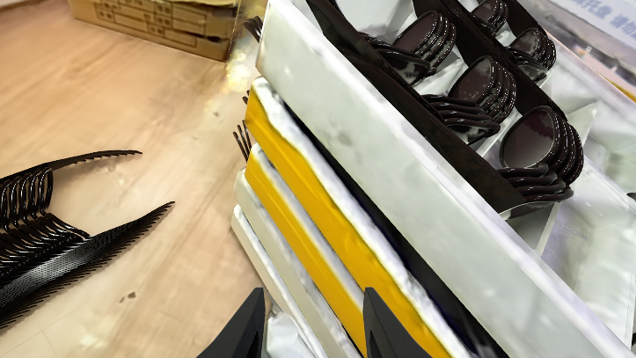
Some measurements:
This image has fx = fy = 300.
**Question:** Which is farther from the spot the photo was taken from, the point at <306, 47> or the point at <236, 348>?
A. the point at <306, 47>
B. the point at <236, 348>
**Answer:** A

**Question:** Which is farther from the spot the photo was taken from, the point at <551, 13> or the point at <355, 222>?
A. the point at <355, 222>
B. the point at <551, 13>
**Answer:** B

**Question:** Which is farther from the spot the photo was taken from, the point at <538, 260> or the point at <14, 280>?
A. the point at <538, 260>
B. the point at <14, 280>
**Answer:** B

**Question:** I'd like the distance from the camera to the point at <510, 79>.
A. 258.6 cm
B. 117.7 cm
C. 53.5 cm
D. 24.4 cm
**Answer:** D

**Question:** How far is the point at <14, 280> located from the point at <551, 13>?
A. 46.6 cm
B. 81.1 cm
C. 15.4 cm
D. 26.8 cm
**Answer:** B

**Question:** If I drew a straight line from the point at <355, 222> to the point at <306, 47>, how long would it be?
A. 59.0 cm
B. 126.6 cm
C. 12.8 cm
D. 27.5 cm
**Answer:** C

